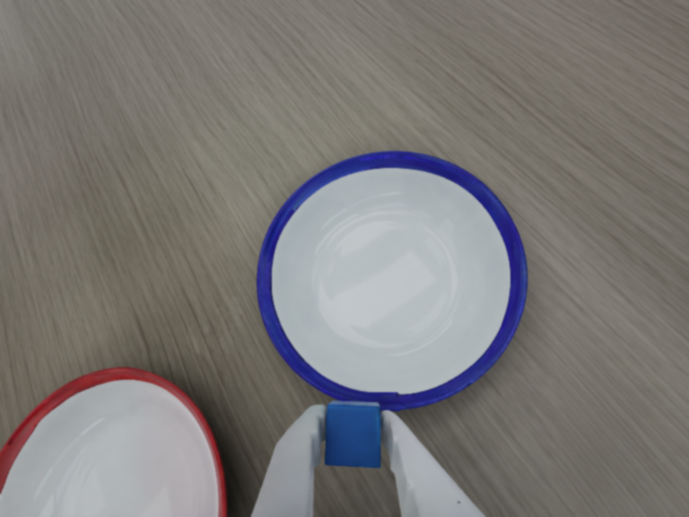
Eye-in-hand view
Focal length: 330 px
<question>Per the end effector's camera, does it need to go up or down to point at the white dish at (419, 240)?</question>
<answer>up</answer>
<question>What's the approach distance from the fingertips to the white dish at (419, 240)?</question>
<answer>86 mm</answer>
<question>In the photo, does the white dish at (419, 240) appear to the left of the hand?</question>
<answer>no</answer>
